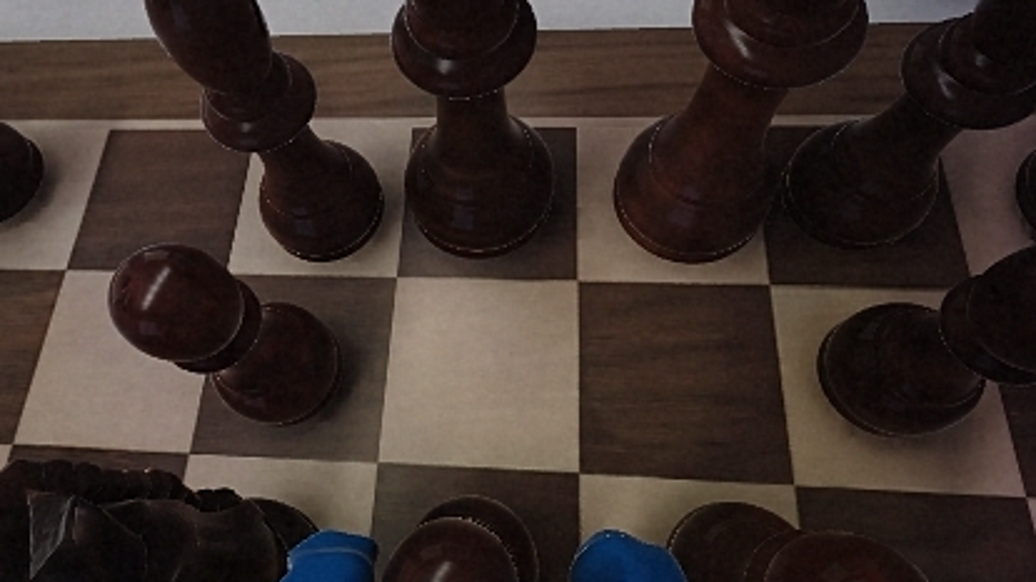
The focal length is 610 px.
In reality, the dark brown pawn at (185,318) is 15 millimetres wide.
